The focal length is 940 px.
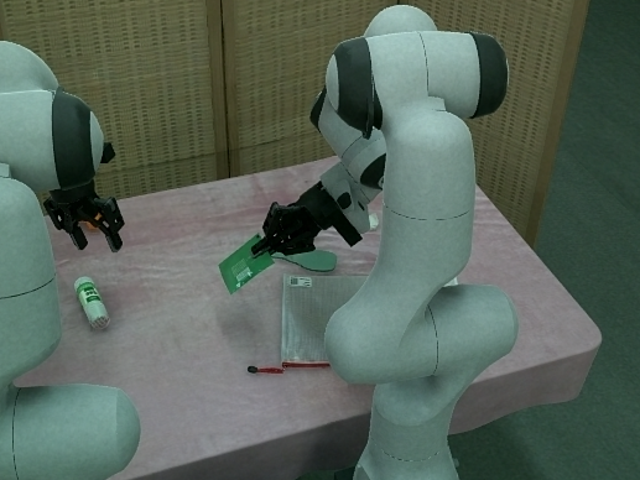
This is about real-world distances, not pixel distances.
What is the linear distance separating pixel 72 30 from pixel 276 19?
47.6 cm

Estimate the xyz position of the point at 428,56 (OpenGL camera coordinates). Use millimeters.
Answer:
(125, 212, -1083)

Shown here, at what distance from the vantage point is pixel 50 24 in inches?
79.91

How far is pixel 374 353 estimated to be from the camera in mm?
1148

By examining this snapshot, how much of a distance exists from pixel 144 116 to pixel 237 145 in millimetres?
258

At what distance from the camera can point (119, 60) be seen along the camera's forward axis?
213.7 centimetres

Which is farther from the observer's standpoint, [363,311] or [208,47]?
[208,47]

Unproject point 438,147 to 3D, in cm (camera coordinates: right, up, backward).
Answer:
(13.2, 10.2, -104.2)

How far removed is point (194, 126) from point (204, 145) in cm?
6.3

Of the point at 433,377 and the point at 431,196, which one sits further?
the point at 433,377

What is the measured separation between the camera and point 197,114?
7.534 ft

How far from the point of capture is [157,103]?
223.9 cm

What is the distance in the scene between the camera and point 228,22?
217.4cm

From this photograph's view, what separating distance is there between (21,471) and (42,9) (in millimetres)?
1255

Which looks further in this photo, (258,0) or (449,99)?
(258,0)

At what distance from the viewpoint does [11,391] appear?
41.40 inches

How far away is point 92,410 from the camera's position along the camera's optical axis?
1038 millimetres
